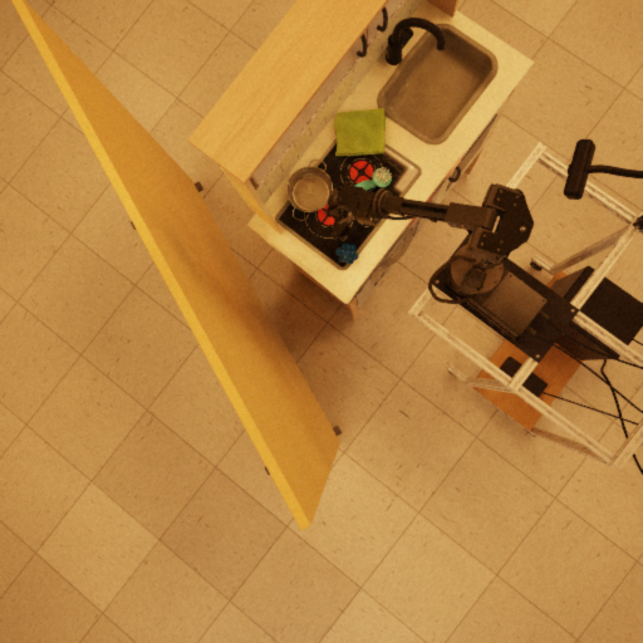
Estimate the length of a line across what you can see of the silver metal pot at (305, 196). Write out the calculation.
Actual size ≈ 9.8 cm
Opposite edges: (290, 202), (328, 177)
Size in pixels = √((328 − 290)² + (202 − 177)²) = 45 px
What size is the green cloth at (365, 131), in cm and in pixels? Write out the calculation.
Actual size ≈ 10.8 cm
Opposite edges: (335, 133), (385, 131)
Size in pixels = √((385 − 335)² + (133 − 131)²) = 50 px
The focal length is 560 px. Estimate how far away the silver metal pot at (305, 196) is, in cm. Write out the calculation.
Distance from the camera = focal length × actual size ÷ size in pixels = 560 × 9.8 ÷ 45 = 122.0 cm
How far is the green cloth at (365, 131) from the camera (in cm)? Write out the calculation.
Distance from the camera = focal length × actual size ÷ size in pixels = 560 × 10.8 ÷ 50 = 121.0 cm
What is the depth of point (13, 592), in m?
1.890
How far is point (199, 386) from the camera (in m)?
1.896
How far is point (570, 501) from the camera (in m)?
1.768
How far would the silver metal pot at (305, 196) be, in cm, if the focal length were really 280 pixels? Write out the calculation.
Distance from the camera = focal length × actual size ÷ size in pixels = 280 × 9.8 ÷ 45 = 61.0 cm
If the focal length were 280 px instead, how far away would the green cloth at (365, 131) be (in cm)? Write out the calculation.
Distance from the camera = focal length × actual size ÷ size in pixels = 280 × 10.8 ÷ 50 = 60.5 cm
